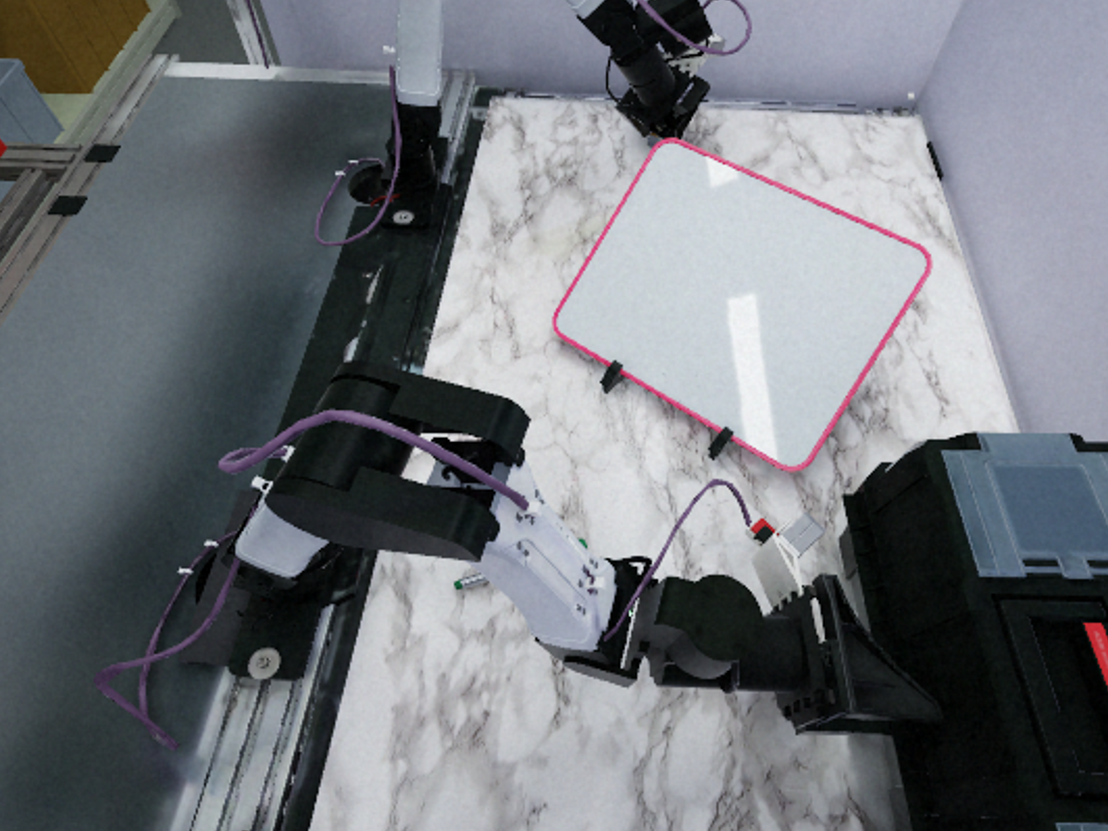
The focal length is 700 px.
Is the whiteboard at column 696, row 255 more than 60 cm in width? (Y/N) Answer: N
